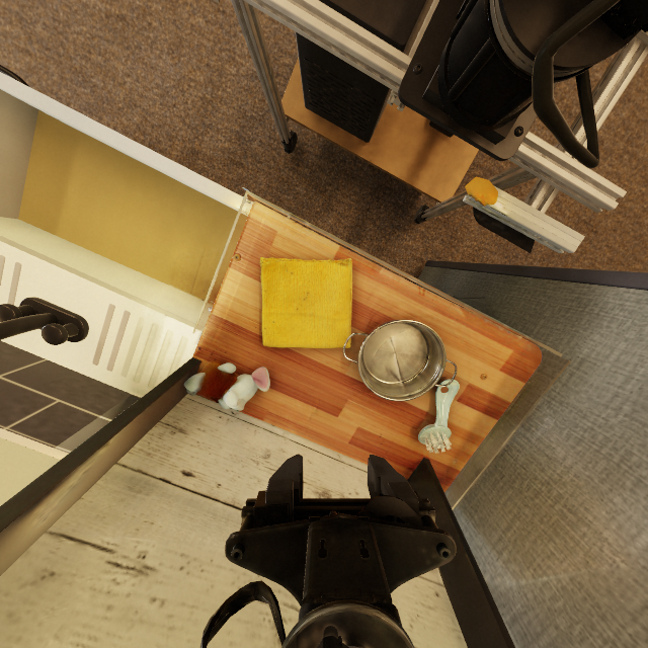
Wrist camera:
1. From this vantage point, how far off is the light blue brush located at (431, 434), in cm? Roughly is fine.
32cm
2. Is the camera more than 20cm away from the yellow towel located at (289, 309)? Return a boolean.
true
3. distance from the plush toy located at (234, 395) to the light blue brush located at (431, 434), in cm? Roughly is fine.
24cm
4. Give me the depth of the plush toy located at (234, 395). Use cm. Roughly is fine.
29cm
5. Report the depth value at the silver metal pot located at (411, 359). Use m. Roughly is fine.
0.31m
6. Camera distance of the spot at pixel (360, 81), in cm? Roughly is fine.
40cm
